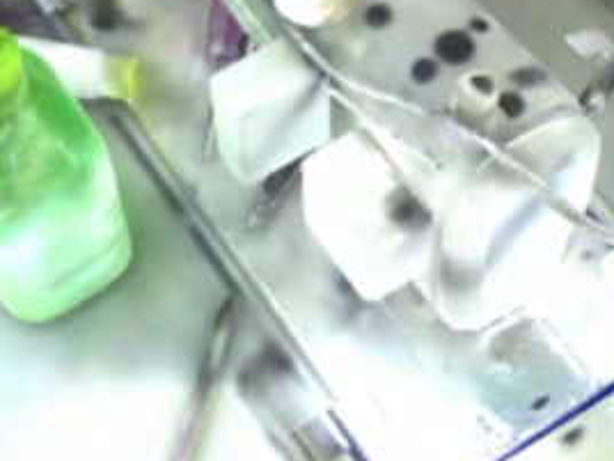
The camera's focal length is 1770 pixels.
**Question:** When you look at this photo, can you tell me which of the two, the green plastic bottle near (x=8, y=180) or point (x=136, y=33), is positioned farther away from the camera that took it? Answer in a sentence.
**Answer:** I think point (x=136, y=33).

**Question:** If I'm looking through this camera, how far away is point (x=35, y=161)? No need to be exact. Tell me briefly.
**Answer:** Somewhere near 0.86 m.

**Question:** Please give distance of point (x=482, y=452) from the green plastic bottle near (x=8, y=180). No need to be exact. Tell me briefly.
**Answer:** Approximately 0.29 m.

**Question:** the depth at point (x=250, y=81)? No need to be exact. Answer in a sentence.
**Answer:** It's roughly 0.80 m from the lens.

